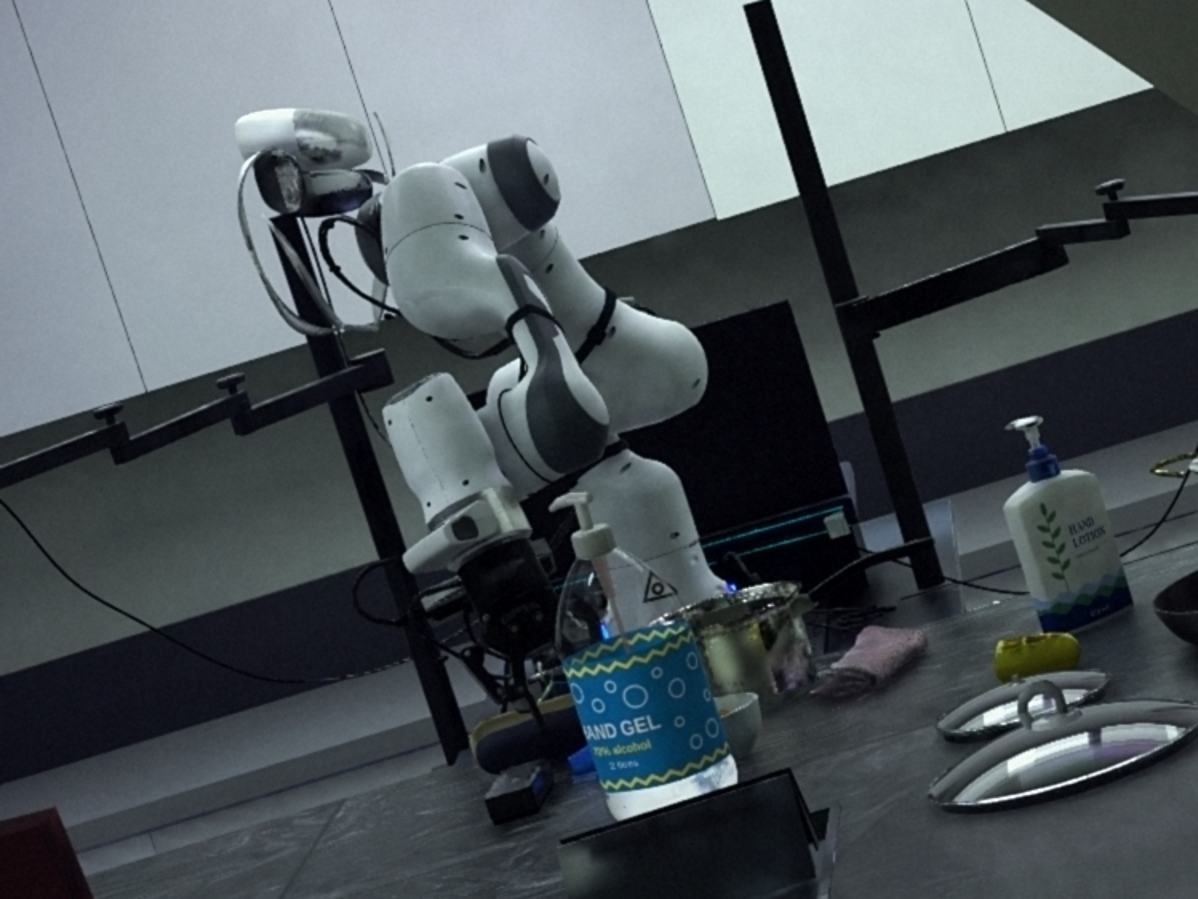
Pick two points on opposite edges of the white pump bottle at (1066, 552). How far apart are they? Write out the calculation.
Actual size ≈ 21.1 cm
Edges: (1027, 417), (1089, 628)
Size in the image = sqrt((1089 - 1027)^2 + (628 - 417)^2) = 220 px
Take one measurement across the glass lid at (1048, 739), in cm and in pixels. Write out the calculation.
Actual size ≈ 21.1 cm
Edges: (948, 768), (1189, 699)
Size in the image = sqrt((1189 - 948)^2 + (768 - 699)^2) = 251 px
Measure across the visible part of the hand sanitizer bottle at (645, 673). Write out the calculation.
Actual size ≈ 12.2 cm
Edges: (572, 698), (700, 656)
Size in the image = sqrt((700 - 572)^2 + (698 - 656)^2) = 135 px
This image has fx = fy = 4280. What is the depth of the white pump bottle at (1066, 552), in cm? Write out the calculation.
Distance = focal length * actual size / size in the image = 4280 * 21.1 / 220 = 410.5 cm
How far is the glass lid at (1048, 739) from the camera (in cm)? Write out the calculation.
Distance = focal length * actual size / size in the image = 4280 * 21.1 / 251 = 359.8 cm
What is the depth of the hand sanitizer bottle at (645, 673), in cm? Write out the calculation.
Distance = focal length * actual size / size in the image = 4280 * 12.2 / 135 = 386.8 cm
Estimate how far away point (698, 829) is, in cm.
350.4
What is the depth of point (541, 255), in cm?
450.4
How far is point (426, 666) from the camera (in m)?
4.926
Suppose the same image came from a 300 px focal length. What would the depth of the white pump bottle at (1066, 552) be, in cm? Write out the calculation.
Distance = focal length * actual size / size in the image = 300 * 21.1 / 220 = 28.8 cm
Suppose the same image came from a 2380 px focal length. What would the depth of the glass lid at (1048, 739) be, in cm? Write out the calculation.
Distance = focal length * actual size / size in the image = 2380 * 21.1 / 251 = 200.1 cm
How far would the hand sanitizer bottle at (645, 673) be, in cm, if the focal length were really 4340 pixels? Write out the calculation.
Distance = focal length * actual size / size in the image = 4340 * 12.2 / 135 = 392.2 cm
